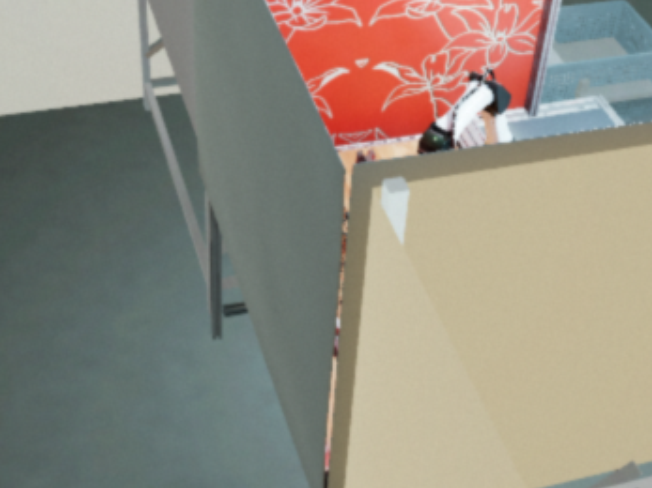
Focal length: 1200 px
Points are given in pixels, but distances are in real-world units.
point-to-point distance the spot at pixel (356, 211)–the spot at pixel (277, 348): 2.7 ft.
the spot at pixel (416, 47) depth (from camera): 11.4 ft.
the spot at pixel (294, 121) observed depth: 7.6 ft.
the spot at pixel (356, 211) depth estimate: 6.8 ft.
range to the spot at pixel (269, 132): 8.4 ft.
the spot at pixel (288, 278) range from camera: 8.5 ft.
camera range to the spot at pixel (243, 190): 9.6 ft.
